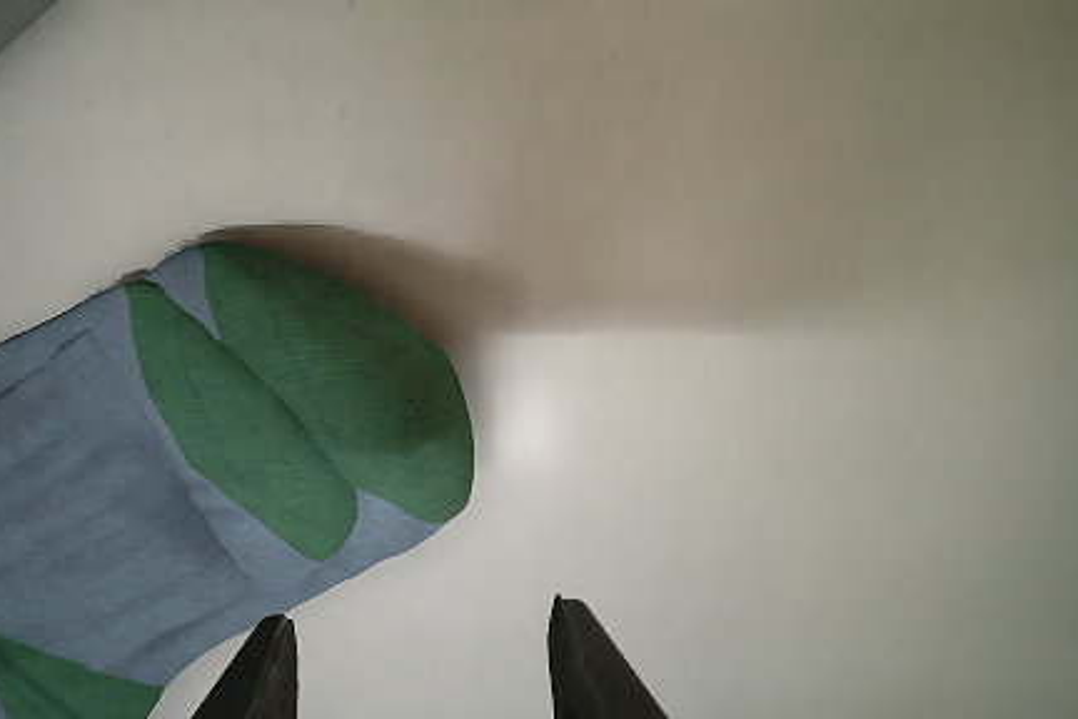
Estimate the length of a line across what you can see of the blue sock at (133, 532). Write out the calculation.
Physical size ≈ 9.1 cm
Opposite edges: (32, 372), (209, 651)
Size in the image = √((209 - 32)² + (651 - 372)²) = 330 px
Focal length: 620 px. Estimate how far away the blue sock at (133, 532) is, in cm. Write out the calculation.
Depth = focal length × physical size / size in the image = 620 × 9.1 / 330 = 17.1 cm
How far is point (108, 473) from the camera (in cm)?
15.2
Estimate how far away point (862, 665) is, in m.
0.203
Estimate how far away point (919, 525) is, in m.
0.184
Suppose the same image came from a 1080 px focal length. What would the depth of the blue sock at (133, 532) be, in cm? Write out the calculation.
Depth = focal length × physical size / size in the image = 1080 × 9.1 / 330 = 29.8 cm
